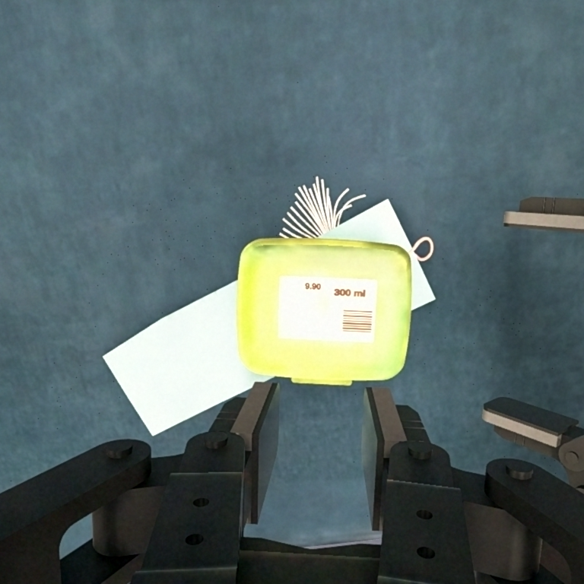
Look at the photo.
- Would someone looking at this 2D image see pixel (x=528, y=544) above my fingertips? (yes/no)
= no
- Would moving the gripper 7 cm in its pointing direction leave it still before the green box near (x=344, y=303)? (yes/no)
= yes
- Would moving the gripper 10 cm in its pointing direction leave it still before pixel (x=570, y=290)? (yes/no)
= yes
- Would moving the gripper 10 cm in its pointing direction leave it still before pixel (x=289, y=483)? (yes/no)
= yes
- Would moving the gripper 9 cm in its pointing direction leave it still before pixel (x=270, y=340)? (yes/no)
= yes
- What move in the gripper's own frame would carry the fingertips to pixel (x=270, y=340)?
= left: 2.9 cm, then down: 1.1 cm, then forward: 12.7 cm
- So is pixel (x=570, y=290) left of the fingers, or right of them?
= right
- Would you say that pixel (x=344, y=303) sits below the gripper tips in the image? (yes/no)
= no
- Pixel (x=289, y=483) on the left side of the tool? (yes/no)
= yes
